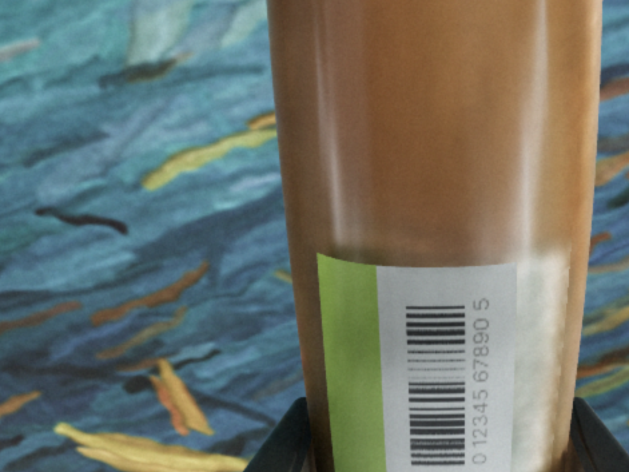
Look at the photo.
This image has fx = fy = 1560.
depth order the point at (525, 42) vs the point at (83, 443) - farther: the point at (83, 443)
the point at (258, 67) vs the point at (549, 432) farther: the point at (258, 67)
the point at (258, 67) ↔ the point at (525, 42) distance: 10.7 cm
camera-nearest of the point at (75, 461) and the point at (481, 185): the point at (481, 185)
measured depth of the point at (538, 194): 14.8 cm
